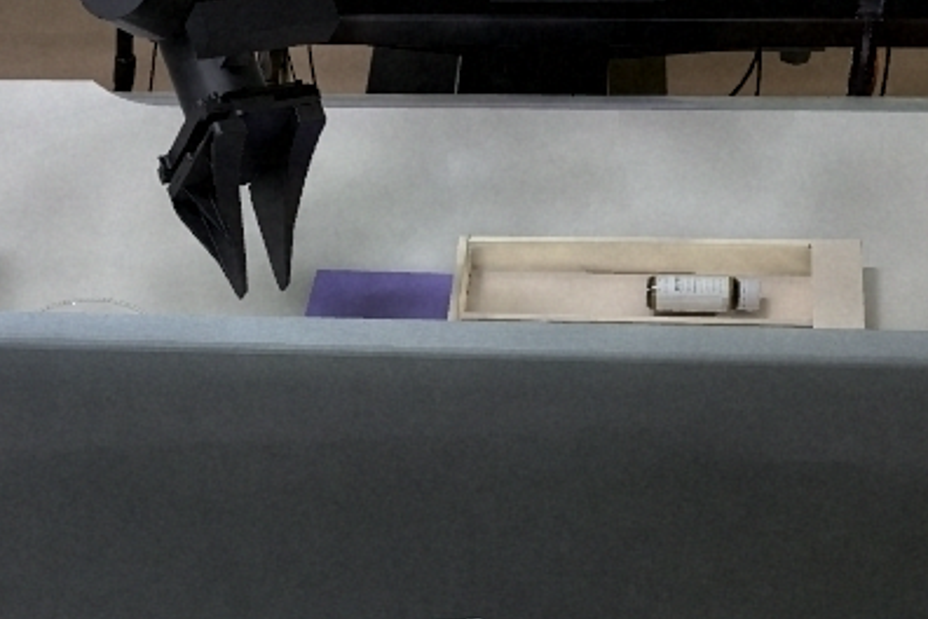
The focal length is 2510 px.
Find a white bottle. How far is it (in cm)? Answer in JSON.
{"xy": [701, 287], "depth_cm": 174.7}
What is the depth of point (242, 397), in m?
1.163
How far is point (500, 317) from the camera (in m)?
1.735
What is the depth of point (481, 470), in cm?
117.9
